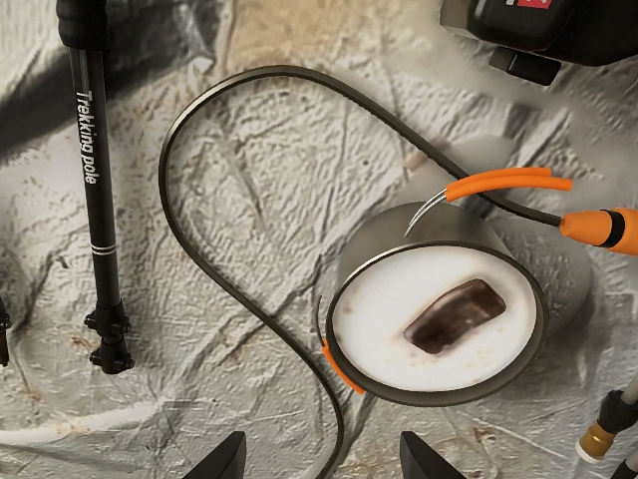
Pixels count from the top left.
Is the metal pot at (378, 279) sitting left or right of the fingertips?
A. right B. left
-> A
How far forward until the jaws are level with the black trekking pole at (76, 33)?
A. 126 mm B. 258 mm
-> A
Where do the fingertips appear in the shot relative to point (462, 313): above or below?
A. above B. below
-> B
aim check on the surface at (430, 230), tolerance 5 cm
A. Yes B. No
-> B
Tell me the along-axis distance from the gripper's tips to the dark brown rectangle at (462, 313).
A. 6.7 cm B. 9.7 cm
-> B
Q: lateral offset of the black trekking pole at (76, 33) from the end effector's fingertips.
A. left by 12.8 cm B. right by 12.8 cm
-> A
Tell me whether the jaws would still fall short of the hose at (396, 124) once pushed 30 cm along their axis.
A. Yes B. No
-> B
